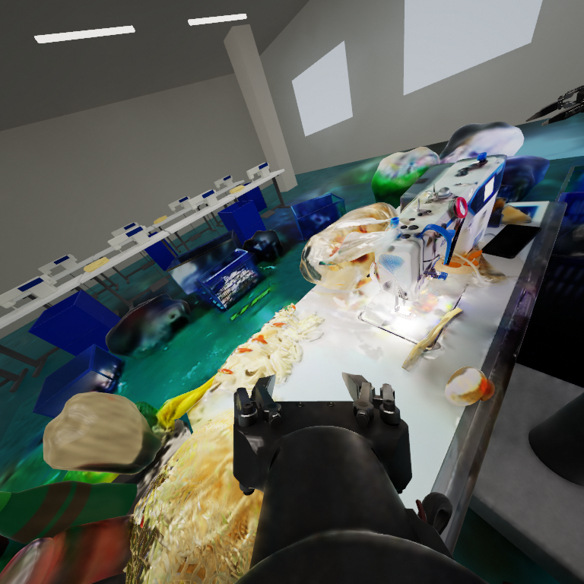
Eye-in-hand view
### distance camera the black phone seen at (499, 245)
Answer in a sentence.
The camera is 542 mm from the black phone seen at (499, 245).

### distance camera the white sewing machine seen at (401, 256)
Answer in a sentence.
The camera is 355 mm from the white sewing machine seen at (401, 256).

### distance camera the spot at (422, 318)
Answer in a sentence.
The camera is 474 mm from the spot at (422, 318).

### distance camera the spot at (197, 401)
Answer in a sentence.
The camera is 514 mm from the spot at (197, 401).

